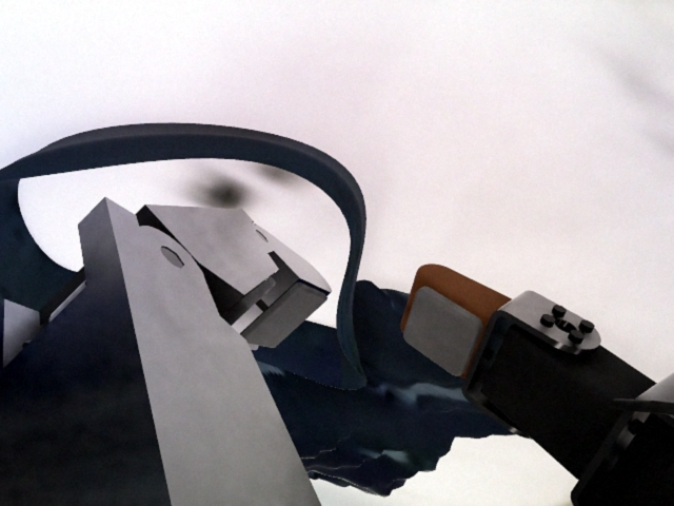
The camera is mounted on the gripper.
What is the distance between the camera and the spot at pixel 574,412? 13.5 cm
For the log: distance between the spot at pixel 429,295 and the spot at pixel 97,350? 11.6 cm
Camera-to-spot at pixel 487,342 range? 15.3 cm
